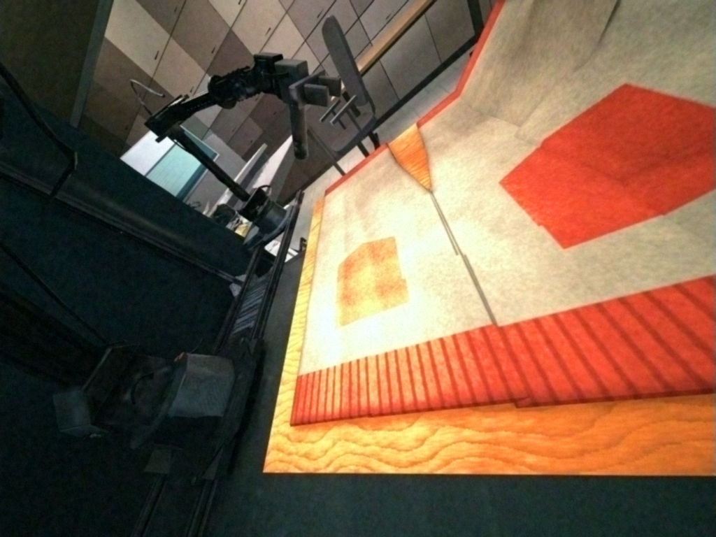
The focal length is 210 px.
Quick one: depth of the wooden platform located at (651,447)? Seen from the camera, the wooden platform located at (651,447) lies at a depth of 6.4 cm.
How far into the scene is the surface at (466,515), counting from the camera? The surface at (466,515) appears at a camera distance of 14.1 cm.
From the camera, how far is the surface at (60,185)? The distance between the camera and the surface at (60,185) comes out to 16.3 cm.
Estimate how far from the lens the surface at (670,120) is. The camera sees the surface at (670,120) at a depth of 9.0 cm.
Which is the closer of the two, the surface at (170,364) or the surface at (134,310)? Looking at the surface at (170,364) and the surface at (134,310), the camera sits closer to the surface at (170,364).
